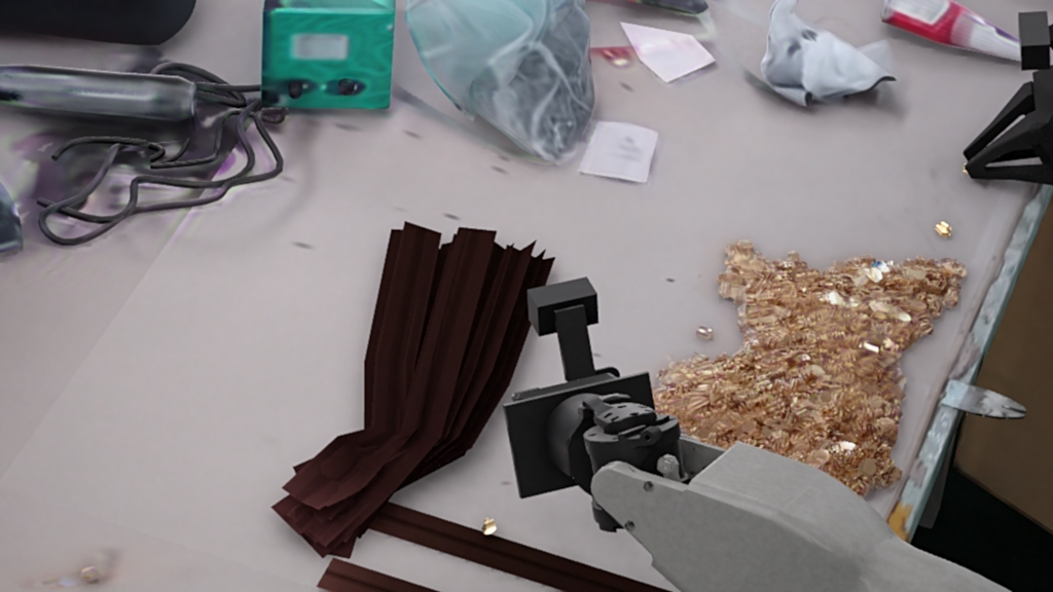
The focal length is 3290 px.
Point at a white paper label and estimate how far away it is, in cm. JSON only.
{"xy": [613, 160], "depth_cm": 260.5}
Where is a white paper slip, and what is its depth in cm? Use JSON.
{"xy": [676, 53], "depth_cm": 270.7}
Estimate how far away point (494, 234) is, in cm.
249.2
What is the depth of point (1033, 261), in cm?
316.8
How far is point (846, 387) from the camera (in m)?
2.42
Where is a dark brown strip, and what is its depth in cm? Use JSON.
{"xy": [561, 576], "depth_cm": 227.9}
